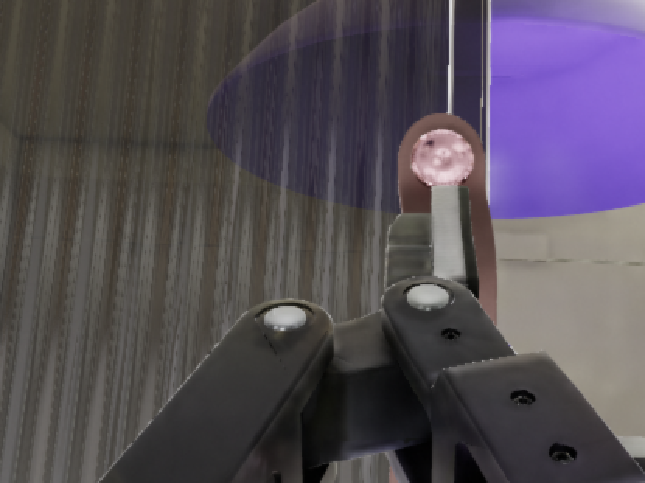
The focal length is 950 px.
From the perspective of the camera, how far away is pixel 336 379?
0.12m

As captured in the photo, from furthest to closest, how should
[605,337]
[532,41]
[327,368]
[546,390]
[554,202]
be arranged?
1. [605,337]
2. [554,202]
3. [532,41]
4. [327,368]
5. [546,390]

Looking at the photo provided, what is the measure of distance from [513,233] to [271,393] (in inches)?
16.65

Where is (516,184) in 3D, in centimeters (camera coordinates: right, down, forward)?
(9.0, -2.7, 43.3)

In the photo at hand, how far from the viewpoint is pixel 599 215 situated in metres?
0.52

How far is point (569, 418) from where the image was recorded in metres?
0.09

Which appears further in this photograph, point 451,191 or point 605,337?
point 605,337

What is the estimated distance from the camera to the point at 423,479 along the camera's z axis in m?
0.12

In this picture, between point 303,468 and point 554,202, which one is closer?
point 303,468

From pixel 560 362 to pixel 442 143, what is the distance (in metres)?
0.30

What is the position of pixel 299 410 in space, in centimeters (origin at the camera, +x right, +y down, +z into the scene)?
(-0.3, 2.0, 11.0)

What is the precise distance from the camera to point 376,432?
0.404 ft

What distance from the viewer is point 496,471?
0.09 m

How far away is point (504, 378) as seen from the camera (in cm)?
9.8

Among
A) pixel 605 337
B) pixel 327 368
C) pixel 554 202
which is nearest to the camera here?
pixel 327 368

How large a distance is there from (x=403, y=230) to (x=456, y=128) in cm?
7.8

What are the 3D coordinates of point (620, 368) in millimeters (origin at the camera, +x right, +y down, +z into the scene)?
(159, 68, 495)

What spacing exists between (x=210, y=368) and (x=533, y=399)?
3.7 cm

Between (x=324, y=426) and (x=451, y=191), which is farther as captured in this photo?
(x=451, y=191)

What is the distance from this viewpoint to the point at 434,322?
0.12m

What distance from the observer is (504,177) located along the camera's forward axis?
43.3 centimetres

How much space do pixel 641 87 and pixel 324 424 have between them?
11.57 inches

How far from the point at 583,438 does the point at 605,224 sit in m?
0.45
